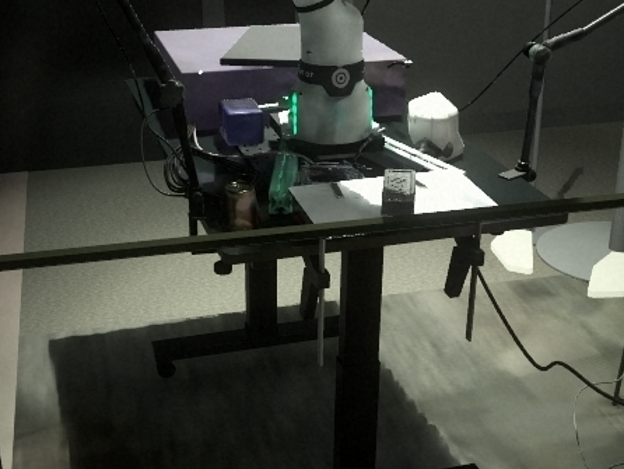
In this image, the depth of the dark cup @ (234, 209) is roughly 1.61 metres.
Along the camera's viewing axis, the purple box @ (245, 123) is 1.96 metres out.
Of the grey flat panel @ (273, 51) and the spot at pixel (280, 378), the one farther from the camera is the spot at pixel (280, 378).
Of the spot at pixel (490, 305) and the spot at pixel (329, 423), the camera is closer to the spot at pixel (329, 423).
